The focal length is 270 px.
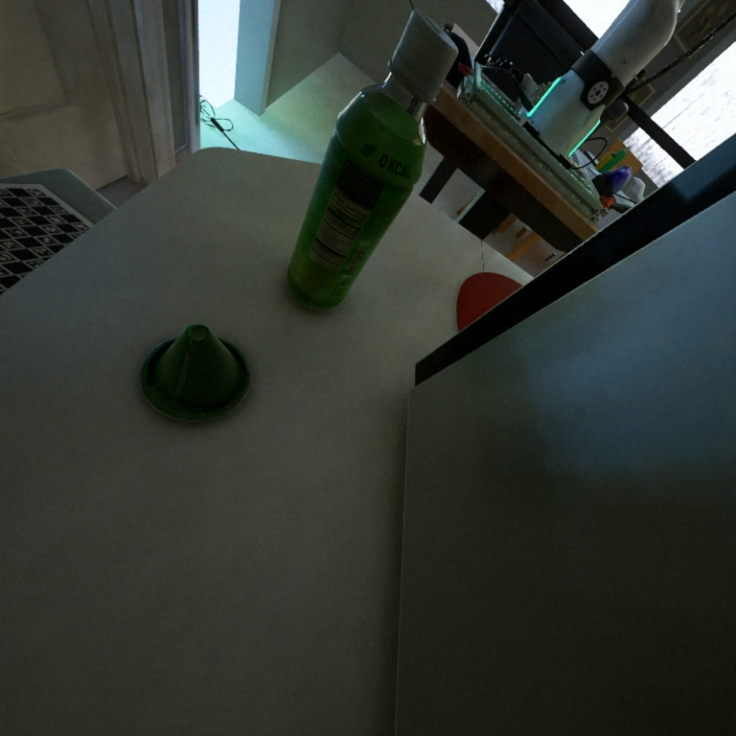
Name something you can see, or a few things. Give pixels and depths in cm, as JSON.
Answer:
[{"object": "green bottle", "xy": [380, 165], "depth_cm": 16.7}, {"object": "green cone funnel", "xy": [203, 399], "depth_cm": 18.8}, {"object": "white bottle cap", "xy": [424, 54], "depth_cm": 13.8}]

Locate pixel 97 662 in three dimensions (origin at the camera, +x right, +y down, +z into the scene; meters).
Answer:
(-0.134, 0.146, 0.135)

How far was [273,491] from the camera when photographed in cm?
20.1

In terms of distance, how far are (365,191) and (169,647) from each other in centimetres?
28.9

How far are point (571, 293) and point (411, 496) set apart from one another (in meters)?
0.172

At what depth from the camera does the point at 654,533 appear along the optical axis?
0.301ft

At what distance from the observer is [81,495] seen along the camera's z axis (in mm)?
156

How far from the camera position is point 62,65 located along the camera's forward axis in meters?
0.730

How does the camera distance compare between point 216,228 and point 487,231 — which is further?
point 487,231

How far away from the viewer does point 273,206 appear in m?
0.328

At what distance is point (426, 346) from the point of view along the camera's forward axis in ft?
1.151

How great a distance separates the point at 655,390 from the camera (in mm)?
103

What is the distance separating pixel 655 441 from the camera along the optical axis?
0.099m

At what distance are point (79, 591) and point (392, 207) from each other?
0.290m

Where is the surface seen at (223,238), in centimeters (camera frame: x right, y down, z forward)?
(-14.6, -13.2, 27.6)

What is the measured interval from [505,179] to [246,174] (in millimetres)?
674

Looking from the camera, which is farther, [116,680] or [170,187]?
[170,187]

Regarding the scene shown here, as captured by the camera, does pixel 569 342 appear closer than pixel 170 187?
Yes
